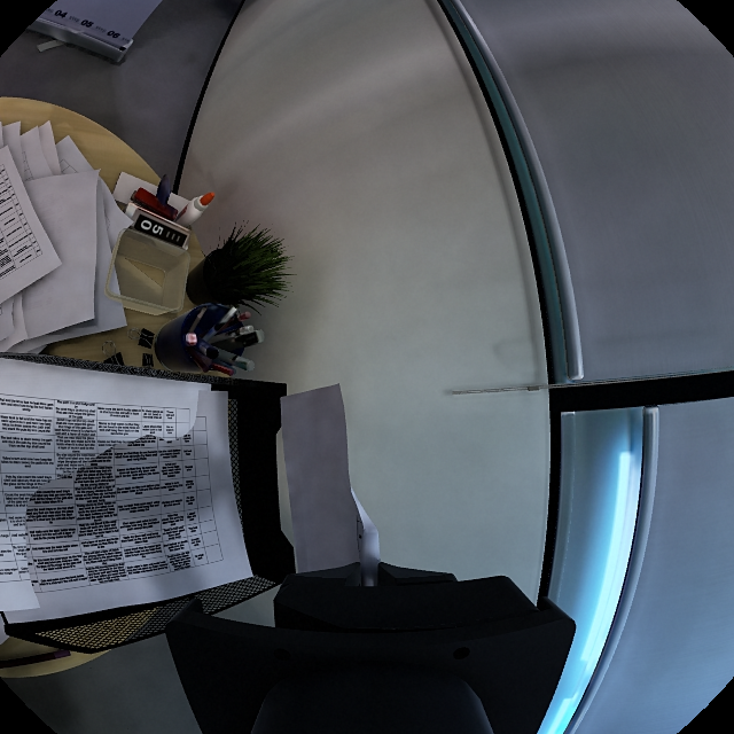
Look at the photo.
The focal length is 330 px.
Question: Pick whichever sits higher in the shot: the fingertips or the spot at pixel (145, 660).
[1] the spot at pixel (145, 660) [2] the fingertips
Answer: 2

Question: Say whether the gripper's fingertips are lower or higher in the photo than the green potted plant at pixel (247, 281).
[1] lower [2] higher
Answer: 1

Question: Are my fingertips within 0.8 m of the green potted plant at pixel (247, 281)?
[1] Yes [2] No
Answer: 1

